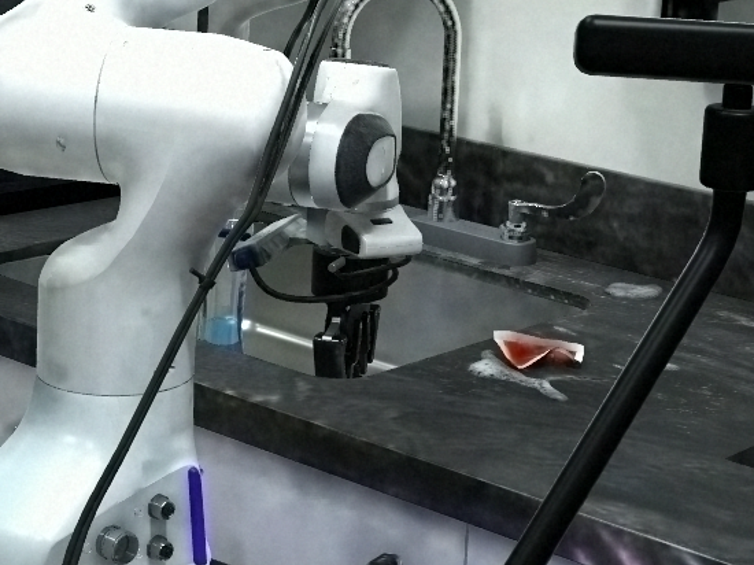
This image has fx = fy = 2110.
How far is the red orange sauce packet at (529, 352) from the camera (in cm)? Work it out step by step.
Real span ≈ 7.3 cm
Opposite edges: (500, 347), (581, 362)
Span in the image = √((581 - 500)² + (362 - 347)²) = 82 px
Depth = focal length × real span / span in the image = 2110 × 7.3 / 82 = 187.8 cm
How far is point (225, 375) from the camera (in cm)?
182.7
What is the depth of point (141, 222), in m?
1.42
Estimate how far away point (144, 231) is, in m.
1.42
